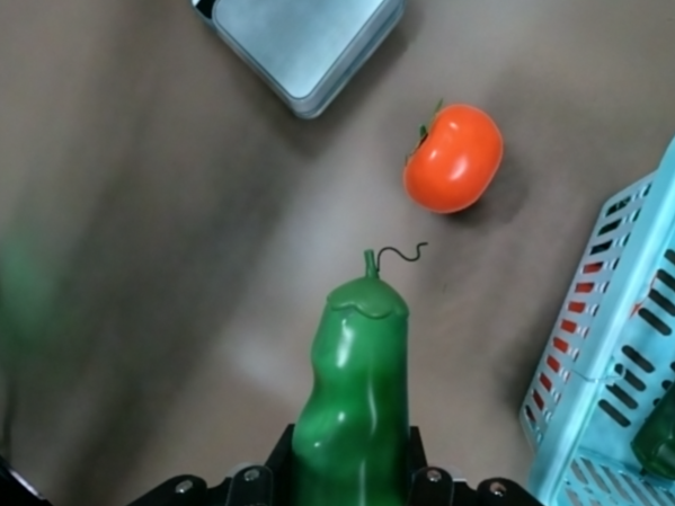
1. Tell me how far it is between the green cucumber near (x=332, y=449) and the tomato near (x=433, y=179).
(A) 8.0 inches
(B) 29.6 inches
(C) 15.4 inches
(A) 8.0 inches
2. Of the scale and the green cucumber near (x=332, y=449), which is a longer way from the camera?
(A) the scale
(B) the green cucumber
(A) the scale
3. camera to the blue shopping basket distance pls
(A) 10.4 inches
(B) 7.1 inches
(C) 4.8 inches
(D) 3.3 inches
(B) 7.1 inches
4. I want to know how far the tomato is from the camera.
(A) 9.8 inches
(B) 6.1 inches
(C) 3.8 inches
(A) 9.8 inches
